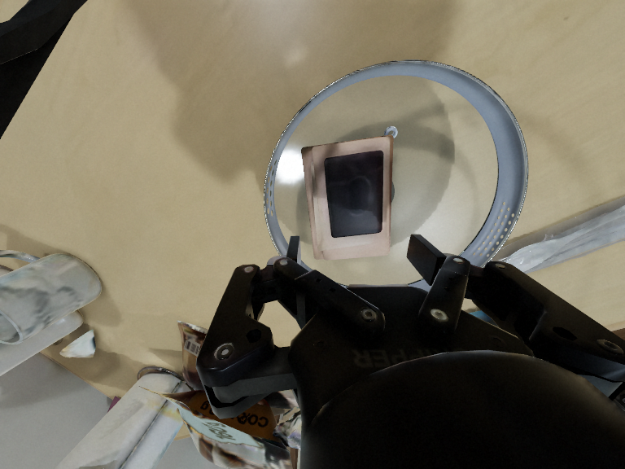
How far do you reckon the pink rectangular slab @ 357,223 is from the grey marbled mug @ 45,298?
Around 46.3 cm
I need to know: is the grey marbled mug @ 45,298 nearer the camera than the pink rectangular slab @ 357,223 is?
No
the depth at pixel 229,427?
Around 32.9 cm
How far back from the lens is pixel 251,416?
Around 35.4 cm
